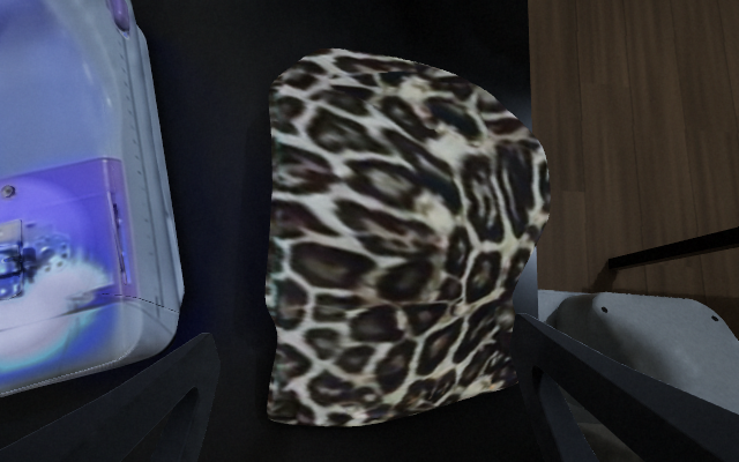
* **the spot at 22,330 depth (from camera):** 18 cm
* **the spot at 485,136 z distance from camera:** 22 cm
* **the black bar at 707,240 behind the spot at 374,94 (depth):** 49 cm
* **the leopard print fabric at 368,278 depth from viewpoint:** 20 cm
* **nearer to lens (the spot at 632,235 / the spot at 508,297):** The spot at 508,297
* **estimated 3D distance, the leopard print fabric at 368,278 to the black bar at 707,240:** 83 cm
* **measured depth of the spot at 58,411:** 24 cm
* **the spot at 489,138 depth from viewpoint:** 22 cm
